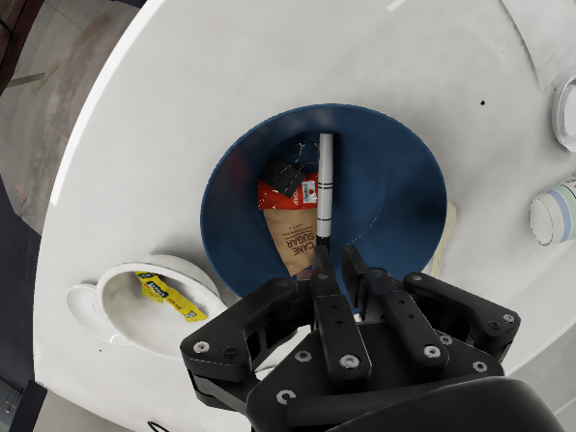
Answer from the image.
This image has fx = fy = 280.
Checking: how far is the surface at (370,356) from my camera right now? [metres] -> 0.077
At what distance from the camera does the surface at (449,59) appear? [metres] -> 0.180
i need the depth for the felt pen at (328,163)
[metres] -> 0.207
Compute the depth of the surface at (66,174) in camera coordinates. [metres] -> 0.221
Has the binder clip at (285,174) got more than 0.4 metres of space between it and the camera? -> No
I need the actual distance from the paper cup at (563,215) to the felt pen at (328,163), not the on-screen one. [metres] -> 0.271
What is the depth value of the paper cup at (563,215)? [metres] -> 0.198
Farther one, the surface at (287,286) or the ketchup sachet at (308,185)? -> ketchup sachet at (308,185)
